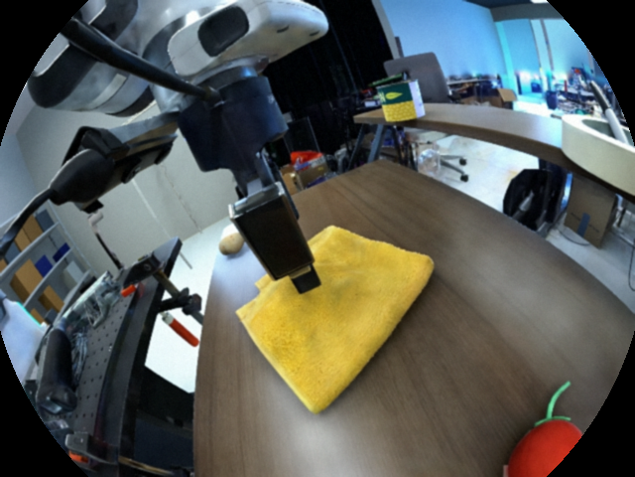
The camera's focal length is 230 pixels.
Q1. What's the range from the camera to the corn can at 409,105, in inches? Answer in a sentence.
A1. Seen from the camera, the corn can at 409,105 lies at a depth of 10.3 inches.

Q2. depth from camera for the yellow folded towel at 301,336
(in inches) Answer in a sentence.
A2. The distance from the camera to the yellow folded towel at 301,336 comes out to 7.6 inches.

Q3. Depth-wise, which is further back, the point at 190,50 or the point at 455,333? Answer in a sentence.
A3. Measured from the camera, the farther of the point at 190,50 and the point at 455,333 is the point at 455,333.

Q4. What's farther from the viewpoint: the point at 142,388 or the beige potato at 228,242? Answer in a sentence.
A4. Seen from the camera, of the point at 142,388 and the beige potato at 228,242 the further one is the beige potato at 228,242.

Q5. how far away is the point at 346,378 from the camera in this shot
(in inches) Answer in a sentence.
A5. Looking through the camera, the point at 346,378 is about 6.0 inches away.

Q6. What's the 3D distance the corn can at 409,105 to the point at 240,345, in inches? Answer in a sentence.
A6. The real-world distance between the corn can at 409,105 and the point at 240,345 is approximately 14.8 inches.

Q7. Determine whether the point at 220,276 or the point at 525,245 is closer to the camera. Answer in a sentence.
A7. Between the point at 220,276 and the point at 525,245, the one more in the foreground is the point at 525,245.

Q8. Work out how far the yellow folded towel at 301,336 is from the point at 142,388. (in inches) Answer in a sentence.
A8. The yellow folded towel at 301,336 and the point at 142,388 sit about 10.2 inches from each other.

